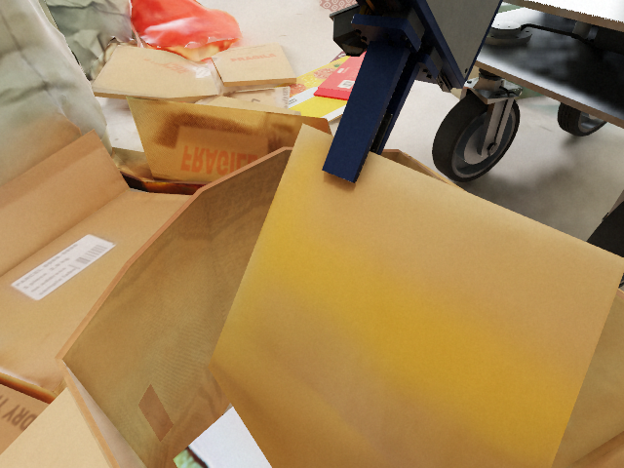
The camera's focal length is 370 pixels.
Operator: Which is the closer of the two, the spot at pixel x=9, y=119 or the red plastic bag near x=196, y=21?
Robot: The spot at pixel x=9, y=119
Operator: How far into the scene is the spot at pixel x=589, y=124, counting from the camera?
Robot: 84.2 centimeters
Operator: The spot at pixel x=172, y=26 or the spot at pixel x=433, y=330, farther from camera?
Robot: The spot at pixel x=172, y=26
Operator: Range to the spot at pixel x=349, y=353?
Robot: 23.4 centimeters
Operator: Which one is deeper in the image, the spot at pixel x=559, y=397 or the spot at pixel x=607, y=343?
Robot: The spot at pixel x=607, y=343
